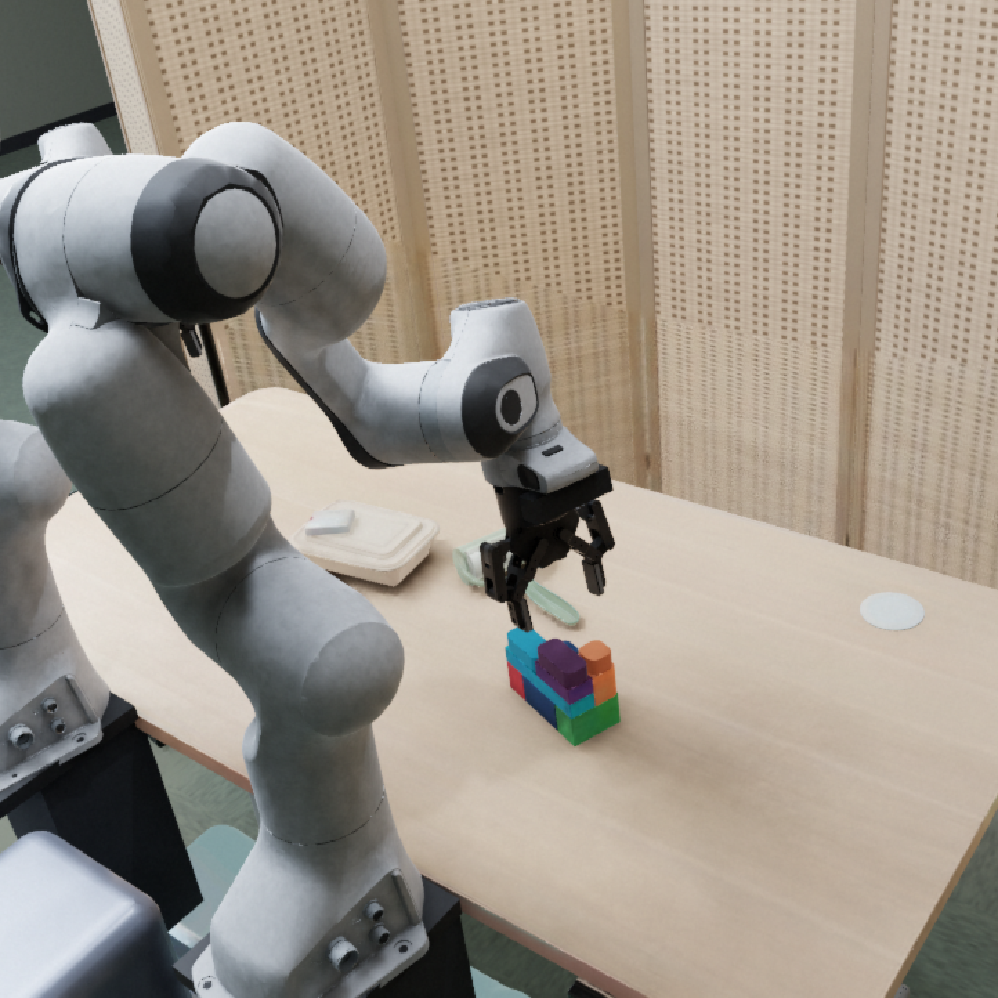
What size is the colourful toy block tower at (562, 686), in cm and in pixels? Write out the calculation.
Actual span: about 11.1 cm
Opposite edges: (557, 638), (569, 742)
Span in pixels = sqrt((569 - 557)^2 + (742 - 638)^2) = 105 px
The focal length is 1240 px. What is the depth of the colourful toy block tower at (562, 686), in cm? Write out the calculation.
Depth = focal length * actual span / span in pixels = 1240 * 11.1 / 105 = 131.1 cm
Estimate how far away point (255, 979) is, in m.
1.037
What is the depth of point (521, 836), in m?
1.215
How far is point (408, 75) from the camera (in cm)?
237.1
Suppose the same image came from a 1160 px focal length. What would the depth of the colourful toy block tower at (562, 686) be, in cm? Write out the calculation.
Depth = focal length * actual span / span in pixels = 1160 * 11.1 / 105 = 122.6 cm
